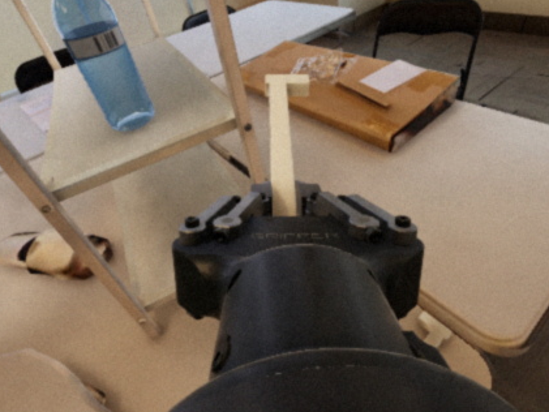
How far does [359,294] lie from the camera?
77 millimetres

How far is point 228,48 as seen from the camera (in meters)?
0.32

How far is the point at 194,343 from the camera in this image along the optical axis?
0.55 metres

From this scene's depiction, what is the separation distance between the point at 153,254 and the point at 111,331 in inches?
5.75

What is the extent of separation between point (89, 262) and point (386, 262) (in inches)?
15.67

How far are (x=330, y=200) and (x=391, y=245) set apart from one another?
3.5 centimetres

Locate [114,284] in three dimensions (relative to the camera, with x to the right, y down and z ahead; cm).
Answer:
(-21.9, 10.4, 44.2)

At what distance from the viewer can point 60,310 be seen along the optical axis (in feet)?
2.04

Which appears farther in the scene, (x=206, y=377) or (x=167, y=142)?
(x=206, y=377)

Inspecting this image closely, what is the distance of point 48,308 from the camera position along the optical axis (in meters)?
0.63

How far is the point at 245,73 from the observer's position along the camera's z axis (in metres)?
1.14

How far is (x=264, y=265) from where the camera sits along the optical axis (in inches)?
3.49

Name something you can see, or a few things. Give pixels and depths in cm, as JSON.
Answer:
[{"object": "brown cardboard box", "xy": [359, 112], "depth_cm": 85.4}, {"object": "black folding chair", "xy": [403, 13], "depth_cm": 148.1}, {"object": "blue water bottle", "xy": [90, 24], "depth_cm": 31.0}, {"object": "off-white shelf rack", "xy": [159, 151], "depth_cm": 37.0}]

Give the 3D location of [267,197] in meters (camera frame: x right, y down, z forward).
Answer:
(-0.004, -0.006, 0.175)

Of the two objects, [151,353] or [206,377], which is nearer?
[206,377]

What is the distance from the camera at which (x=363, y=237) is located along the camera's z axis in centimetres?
12.1

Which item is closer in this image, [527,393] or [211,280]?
[211,280]

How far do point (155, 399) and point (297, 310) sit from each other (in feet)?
1.75
